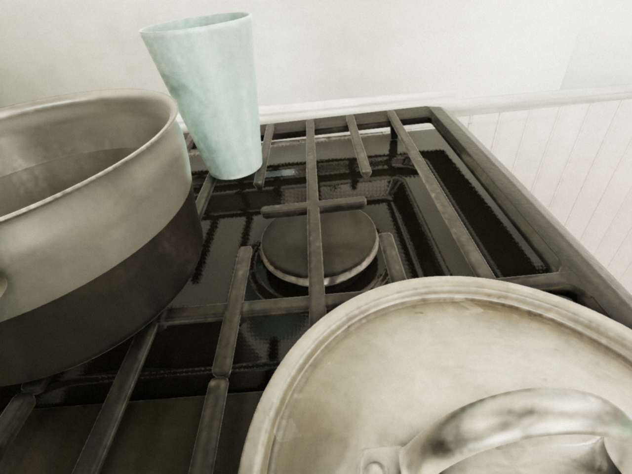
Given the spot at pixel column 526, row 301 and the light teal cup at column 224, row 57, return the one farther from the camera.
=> the light teal cup at column 224, row 57
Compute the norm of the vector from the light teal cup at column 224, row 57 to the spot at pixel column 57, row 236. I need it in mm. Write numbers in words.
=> one hundred eighty-eight millimetres
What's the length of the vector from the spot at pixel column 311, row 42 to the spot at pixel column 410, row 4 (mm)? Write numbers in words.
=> one hundred thirty-two millimetres
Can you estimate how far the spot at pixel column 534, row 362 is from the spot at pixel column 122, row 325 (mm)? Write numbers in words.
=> one hundred ninety-eight millimetres
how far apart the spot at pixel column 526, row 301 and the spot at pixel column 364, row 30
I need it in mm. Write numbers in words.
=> four hundred ten millimetres
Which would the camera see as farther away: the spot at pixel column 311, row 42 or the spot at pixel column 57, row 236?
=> the spot at pixel column 311, row 42
